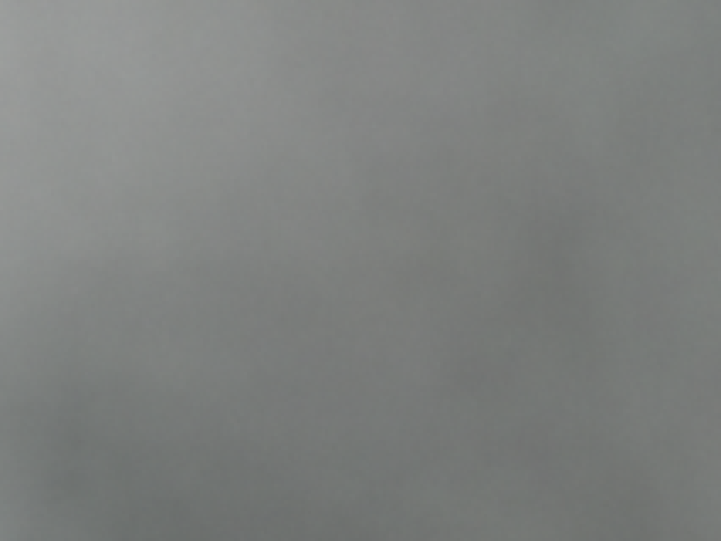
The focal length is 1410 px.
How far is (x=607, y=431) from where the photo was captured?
126 mm

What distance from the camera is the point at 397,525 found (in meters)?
0.130

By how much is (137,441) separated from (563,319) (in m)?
0.040

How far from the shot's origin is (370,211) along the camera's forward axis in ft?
0.399

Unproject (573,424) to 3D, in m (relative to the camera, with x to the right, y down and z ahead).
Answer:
(0.019, 0.014, 0.126)

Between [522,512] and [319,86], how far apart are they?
0.043 metres

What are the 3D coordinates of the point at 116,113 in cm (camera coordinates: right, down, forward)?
(-2.0, -1.3, 12.0)

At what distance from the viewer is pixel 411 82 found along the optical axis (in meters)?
0.118

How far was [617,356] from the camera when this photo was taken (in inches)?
4.89

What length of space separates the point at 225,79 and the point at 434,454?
3.8cm

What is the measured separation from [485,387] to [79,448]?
38mm

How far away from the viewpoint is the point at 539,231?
12.1 centimetres

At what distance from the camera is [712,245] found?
121 millimetres

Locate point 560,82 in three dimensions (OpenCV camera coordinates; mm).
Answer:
(17, -16, 118)

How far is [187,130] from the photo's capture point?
120 mm

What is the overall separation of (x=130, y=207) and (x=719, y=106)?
1.99 inches

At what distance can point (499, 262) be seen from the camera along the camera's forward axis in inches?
4.82

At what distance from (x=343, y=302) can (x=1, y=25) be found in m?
0.037
